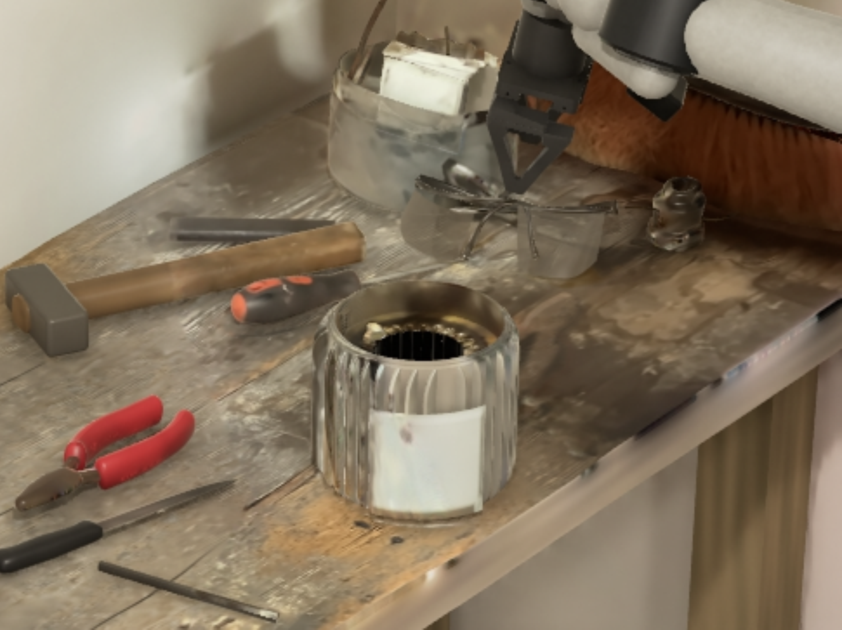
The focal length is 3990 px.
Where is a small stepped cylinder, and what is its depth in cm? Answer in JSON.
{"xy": [684, 223], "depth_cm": 322.7}
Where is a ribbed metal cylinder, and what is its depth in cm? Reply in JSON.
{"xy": [431, 405], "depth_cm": 281.9}
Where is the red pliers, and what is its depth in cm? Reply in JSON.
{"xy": [91, 434], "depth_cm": 292.1}
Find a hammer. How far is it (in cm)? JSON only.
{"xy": [37, 306], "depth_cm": 308.7}
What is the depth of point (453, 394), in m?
2.83
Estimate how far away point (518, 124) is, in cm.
306.6
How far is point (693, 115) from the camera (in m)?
3.27
